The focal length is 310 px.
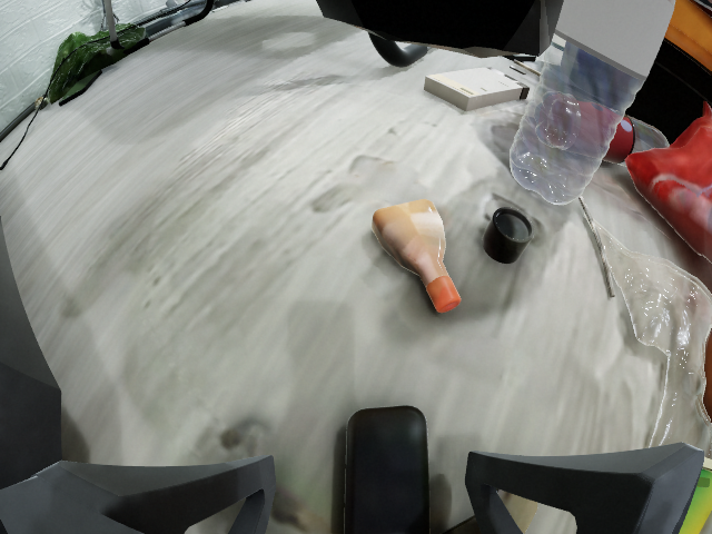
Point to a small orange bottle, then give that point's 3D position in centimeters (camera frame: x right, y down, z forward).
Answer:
[393, 225], at (1.8, -2.0, 14.7)

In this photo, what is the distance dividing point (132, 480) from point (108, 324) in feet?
0.460

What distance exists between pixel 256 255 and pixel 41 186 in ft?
1.023

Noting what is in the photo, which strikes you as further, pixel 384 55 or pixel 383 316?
pixel 384 55

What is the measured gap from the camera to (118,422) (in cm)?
10.5

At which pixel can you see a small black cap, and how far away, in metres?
(497, 236), 0.143 metres

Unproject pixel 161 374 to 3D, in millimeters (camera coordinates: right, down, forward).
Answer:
(-91, 50, 120)

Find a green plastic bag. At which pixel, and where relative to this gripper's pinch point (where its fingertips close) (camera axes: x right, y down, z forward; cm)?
[83,63], offset (-60.6, -52.0, 30.1)

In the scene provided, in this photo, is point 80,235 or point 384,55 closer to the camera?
point 80,235

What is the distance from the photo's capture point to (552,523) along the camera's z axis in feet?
0.269

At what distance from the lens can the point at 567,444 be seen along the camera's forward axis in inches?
3.99

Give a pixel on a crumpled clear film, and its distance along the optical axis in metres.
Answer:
(658, 317), 0.113 metres

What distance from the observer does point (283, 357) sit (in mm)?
128

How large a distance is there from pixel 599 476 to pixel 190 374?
147 mm

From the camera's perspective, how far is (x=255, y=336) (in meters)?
0.133

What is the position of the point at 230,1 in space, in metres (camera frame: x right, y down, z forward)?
(-0.407, -0.863, 0.695)

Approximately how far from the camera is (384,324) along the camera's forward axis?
0.136m

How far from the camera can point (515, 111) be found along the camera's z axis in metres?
0.250

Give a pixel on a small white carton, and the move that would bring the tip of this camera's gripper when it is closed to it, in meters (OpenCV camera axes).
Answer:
[465,94], offset (0.089, -0.222, 0.139)

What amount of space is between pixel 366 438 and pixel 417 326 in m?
0.056

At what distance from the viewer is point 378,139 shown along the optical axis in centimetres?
21.2

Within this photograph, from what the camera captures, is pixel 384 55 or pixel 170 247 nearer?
pixel 170 247
